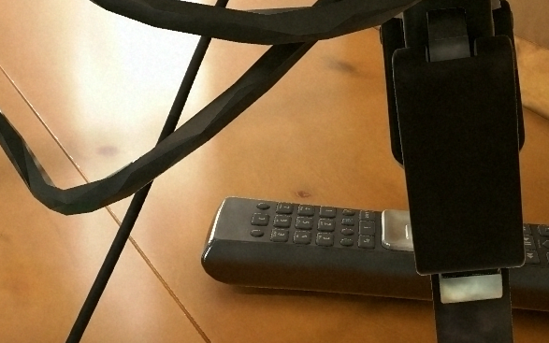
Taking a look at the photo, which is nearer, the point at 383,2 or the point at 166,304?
the point at 383,2

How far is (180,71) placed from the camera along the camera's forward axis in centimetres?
71.0

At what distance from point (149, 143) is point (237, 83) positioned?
0.443 metres

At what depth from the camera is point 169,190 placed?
0.536 metres

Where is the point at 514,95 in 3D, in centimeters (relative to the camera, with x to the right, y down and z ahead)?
(5.4, -1.7, 23.5)

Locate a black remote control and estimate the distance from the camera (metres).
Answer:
(267, 240), 0.429 metres

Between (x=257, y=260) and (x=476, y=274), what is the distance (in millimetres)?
169

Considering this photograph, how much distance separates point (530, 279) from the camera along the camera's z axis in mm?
422

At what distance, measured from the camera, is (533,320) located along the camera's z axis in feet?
1.430

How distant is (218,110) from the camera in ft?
0.504

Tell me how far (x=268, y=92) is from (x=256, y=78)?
1.730ft

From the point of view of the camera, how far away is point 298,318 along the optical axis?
42.8cm

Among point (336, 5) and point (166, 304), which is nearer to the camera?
point (336, 5)

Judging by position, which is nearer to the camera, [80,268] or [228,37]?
[228,37]

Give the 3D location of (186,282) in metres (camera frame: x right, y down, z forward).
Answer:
(-0.039, 0.049, 0.450)

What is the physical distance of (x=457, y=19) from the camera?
0.257 meters

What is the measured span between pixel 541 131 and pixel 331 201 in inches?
6.89

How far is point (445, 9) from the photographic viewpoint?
26.3cm
